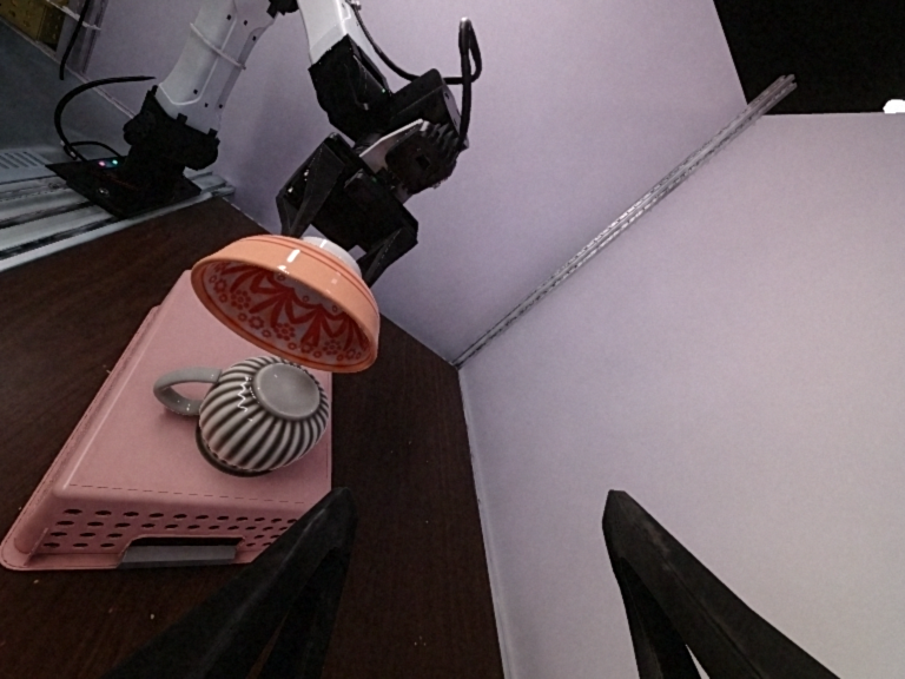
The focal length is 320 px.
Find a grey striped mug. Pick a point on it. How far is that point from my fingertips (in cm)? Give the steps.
Where the fingertips would meet: pixel (474, 508), depth ≈ 9.4 cm
Grey striped mug: pixel (278, 408), depth ≈ 26.0 cm
Forward = object depth - fingertip depth = 26.0 - 9.4 = 16.6 cm
Right of the fingertips ≈ -14.7 cm
Down from the fingertips ≈ 0.7 cm
Straight-line distance = sqrt(forward^2 + right^2 + down^2) = sqrt(16.6^2 + (-14.7)^2 + 0.7^2) = 22.2 cm
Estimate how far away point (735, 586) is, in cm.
35.8
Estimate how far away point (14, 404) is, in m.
0.268
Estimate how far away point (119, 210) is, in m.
0.452
